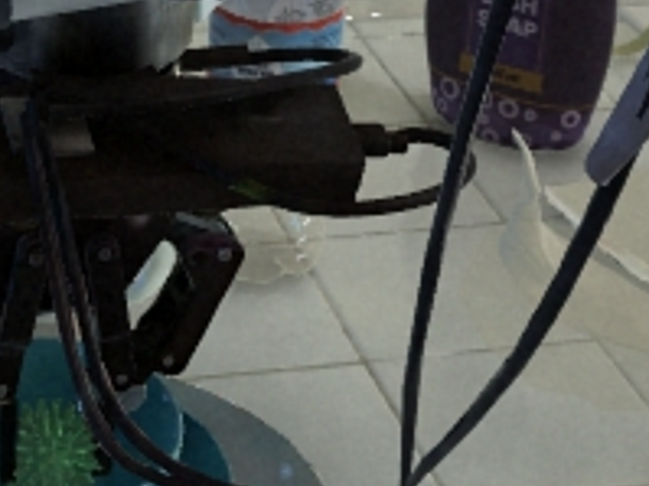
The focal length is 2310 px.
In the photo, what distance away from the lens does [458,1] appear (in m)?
1.225

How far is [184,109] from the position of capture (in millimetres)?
741

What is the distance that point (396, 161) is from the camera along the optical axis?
4.009ft

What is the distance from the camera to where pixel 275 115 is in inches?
29.40

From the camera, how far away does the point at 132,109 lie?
719mm

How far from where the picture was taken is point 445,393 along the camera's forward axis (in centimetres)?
103.1
